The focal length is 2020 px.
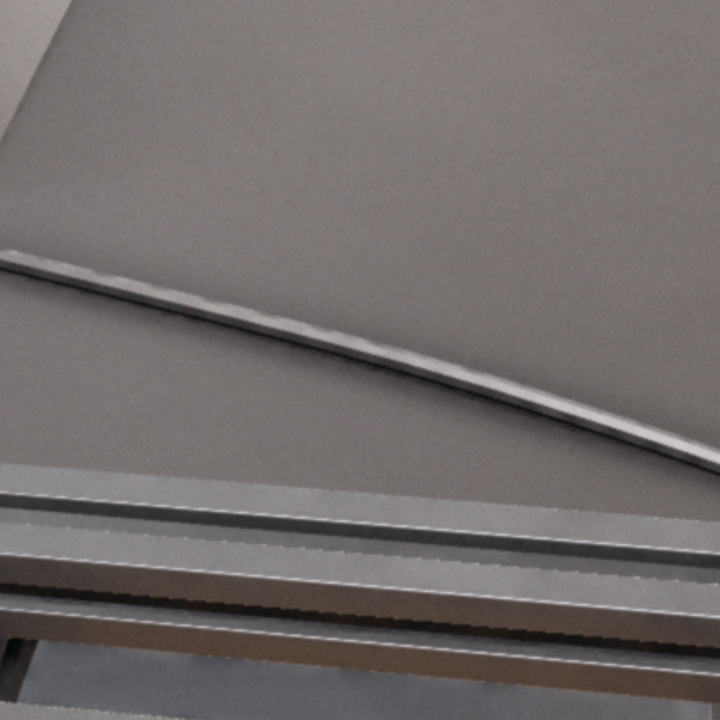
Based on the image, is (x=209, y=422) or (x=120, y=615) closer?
(x=120, y=615)

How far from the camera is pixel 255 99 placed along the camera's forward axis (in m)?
0.651

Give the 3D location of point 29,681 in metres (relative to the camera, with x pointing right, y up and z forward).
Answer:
(-0.129, -0.126, 0.792)

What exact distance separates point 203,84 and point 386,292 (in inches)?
4.91

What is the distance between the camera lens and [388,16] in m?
0.687

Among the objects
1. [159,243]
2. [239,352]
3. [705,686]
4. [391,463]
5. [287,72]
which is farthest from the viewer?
[287,72]

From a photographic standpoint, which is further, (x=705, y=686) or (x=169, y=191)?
(x=169, y=191)

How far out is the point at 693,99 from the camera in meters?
0.642

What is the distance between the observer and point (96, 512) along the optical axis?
0.485 m

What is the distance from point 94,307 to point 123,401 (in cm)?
4.2

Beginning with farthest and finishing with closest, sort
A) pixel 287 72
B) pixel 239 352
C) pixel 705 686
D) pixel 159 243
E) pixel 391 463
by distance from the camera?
pixel 287 72 > pixel 159 243 > pixel 239 352 > pixel 391 463 > pixel 705 686

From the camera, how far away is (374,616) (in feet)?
1.547

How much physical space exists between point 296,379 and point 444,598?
11.0 cm

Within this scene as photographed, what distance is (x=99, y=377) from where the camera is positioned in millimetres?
552

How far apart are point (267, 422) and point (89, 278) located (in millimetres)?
76

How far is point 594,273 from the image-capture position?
1.894ft

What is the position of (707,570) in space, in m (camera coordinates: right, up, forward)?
(0.080, -0.049, 0.464)

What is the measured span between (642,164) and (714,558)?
0.187 m

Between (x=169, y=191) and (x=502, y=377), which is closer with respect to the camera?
(x=502, y=377)

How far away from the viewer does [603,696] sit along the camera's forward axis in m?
0.773

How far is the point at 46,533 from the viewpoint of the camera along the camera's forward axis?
1.557ft

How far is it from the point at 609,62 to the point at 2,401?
0.238 metres

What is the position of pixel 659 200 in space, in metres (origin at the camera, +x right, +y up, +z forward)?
(0.090, 0.048, 0.602)
